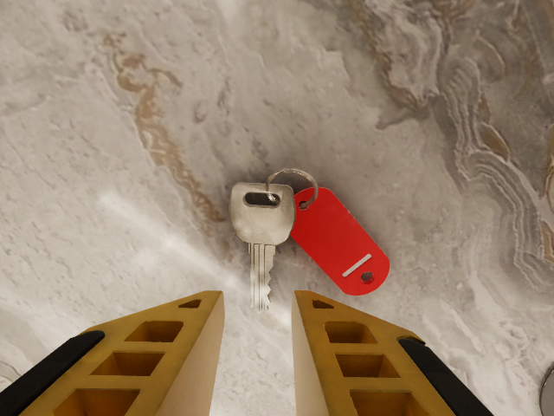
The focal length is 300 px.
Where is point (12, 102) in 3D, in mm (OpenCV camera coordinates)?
(-89, -35, 103)

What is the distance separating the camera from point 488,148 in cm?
11.0

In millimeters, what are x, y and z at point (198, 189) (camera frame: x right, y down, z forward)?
(-29, -7, 111)

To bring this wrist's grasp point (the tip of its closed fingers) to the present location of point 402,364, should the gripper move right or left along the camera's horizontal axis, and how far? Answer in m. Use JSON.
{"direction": "right", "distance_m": 0.030}

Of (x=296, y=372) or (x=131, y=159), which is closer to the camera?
(x=296, y=372)

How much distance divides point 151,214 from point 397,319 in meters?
0.107

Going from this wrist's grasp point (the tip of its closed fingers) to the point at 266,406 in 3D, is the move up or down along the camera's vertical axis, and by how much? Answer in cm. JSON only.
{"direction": "down", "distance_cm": 5.9}

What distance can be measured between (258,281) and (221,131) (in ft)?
0.187

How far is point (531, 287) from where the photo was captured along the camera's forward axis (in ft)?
0.407

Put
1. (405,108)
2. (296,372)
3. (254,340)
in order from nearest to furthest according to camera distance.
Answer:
(296,372) → (405,108) → (254,340)

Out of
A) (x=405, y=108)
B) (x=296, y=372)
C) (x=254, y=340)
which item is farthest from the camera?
(x=254, y=340)

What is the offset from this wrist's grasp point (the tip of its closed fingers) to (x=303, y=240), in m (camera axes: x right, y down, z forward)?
(0.016, -0.017, 0.013)

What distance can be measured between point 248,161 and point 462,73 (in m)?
0.079

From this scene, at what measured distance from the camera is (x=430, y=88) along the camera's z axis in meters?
0.104

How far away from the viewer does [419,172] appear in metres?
0.111

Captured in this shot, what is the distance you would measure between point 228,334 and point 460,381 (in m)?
0.092

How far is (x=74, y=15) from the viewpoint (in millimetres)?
97

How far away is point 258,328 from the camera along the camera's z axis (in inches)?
4.96

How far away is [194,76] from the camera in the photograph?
10.2 cm

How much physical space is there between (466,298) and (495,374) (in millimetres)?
42

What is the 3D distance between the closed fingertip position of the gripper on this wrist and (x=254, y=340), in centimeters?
3.8

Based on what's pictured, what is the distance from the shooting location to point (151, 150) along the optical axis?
107 mm

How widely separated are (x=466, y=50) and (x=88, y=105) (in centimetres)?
12.8

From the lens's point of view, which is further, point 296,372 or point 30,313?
point 30,313

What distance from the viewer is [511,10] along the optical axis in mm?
99

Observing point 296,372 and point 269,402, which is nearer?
point 296,372

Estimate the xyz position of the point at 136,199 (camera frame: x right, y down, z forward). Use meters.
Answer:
(-0.051, -0.003, 0.112)
